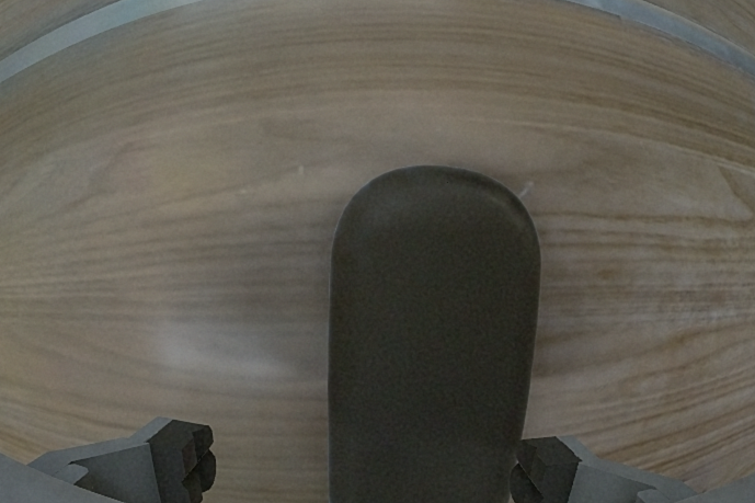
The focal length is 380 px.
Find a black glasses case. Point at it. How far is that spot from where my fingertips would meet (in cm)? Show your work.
Where the fingertips would meet: pixel (363, 462), depth ≈ 8.9 cm
Black glasses case: pixel (435, 333), depth ≈ 10.1 cm
Ahead = object depth − fingertip depth = 10.1 − 8.9 = 1.2 cm
Right of the fingertips ≈ 1.9 cm
Down from the fingertips ≈ -3.2 cm
Total distance = √(ahead² + right² + down²) = √(1.2² + 1.9² + (-3.2)²) = 3.9 cm
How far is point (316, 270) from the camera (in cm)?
13.3
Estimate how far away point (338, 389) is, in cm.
10.5
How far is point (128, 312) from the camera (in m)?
0.133
